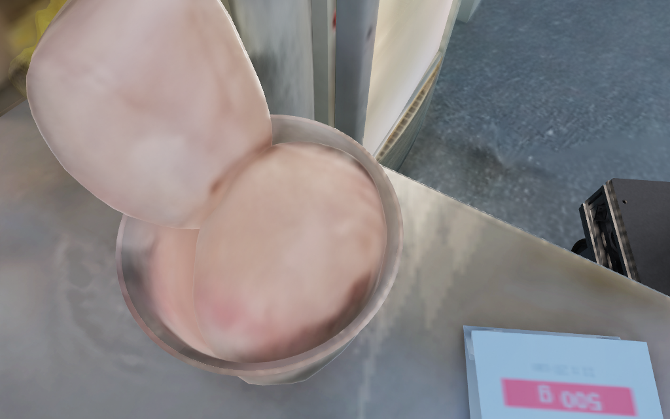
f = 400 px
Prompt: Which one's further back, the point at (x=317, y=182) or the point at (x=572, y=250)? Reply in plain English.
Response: The point at (x=572, y=250), I'd say.

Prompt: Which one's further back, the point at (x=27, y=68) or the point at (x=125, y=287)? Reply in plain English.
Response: The point at (x=27, y=68), I'd say.

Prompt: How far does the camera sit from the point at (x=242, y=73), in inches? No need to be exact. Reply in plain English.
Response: Around 10 in.

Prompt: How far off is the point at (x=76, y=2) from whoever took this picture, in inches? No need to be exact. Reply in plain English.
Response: Somewhere near 8 in.

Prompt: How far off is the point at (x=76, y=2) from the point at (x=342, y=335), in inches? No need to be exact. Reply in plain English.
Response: They're about 9 in apart.

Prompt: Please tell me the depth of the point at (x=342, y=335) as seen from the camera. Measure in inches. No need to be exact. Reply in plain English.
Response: 9 in from the camera.

